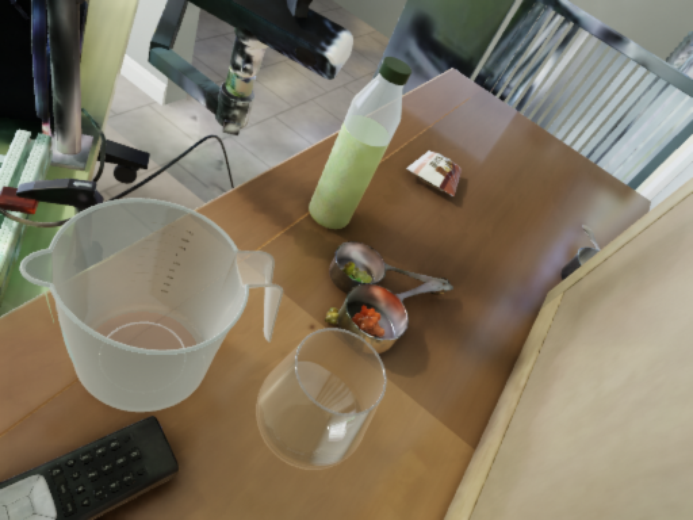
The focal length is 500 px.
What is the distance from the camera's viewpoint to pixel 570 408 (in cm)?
38.9

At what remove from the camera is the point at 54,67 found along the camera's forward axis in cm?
58.7

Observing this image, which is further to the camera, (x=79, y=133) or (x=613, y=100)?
(x=613, y=100)

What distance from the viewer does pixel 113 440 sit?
35.7cm

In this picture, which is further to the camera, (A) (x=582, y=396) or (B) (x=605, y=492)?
(A) (x=582, y=396)

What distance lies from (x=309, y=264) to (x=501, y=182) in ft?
1.46

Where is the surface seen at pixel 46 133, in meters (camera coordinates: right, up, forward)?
(-0.395, 0.167, 0.664)

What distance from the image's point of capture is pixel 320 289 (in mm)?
556

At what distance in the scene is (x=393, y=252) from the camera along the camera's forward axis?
64.0 cm

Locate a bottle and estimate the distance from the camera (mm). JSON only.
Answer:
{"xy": [366, 152], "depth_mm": 539}

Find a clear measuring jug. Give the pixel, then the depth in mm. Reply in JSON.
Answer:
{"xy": [122, 328], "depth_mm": 441}

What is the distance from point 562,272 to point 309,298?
0.41 metres

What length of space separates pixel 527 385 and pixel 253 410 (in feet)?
0.89

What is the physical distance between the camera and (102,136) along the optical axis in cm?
72.4

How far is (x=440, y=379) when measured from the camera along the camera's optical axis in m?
0.53

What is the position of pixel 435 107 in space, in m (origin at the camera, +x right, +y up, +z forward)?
(0.168, 0.289, 0.956)

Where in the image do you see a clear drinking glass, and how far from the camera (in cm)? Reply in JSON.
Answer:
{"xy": [348, 385], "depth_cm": 44.5}

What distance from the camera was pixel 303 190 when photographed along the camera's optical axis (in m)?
0.66

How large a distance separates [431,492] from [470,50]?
122.2cm

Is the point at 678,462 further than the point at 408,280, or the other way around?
the point at 408,280
